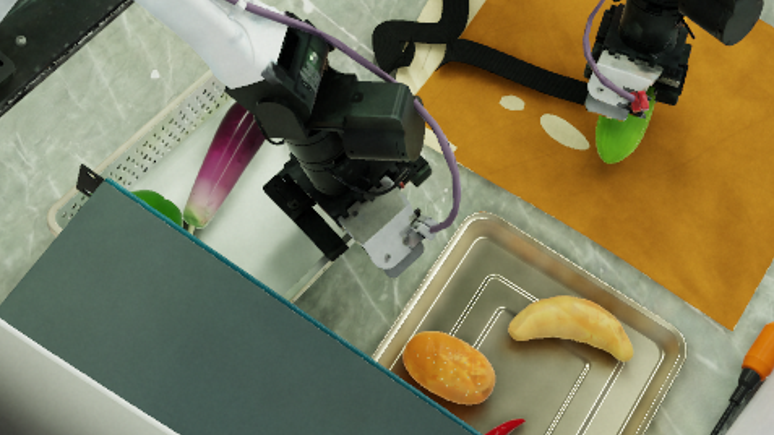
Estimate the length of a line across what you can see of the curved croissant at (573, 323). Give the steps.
True span ≈ 10.3 cm
Opposite edges: (518, 313), (626, 334)
Span in the image = √((626 − 518)² + (334 − 313)²) = 110 px
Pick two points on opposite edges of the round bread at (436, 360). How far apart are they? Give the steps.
True span ≈ 8.8 cm
Opposite edges: (405, 345), (493, 389)
Span in the image = √((493 − 405)² + (389 − 345)²) = 98 px
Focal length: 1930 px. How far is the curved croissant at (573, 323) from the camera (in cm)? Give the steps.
Depth = focal length × true span / span in the image = 1930 × 10.3 / 110 = 180.7 cm
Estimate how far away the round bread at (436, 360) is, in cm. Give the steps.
Depth = focal length × true span / span in the image = 1930 × 8.8 / 98 = 173.3 cm
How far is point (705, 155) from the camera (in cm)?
195.1
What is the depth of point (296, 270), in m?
1.808
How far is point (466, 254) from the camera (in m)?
1.850
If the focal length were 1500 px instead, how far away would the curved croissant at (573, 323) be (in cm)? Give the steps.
Depth = focal length × true span / span in the image = 1500 × 10.3 / 110 = 140.5 cm
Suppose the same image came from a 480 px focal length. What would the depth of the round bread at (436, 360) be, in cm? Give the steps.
Depth = focal length × true span / span in the image = 480 × 8.8 / 98 = 43.1 cm
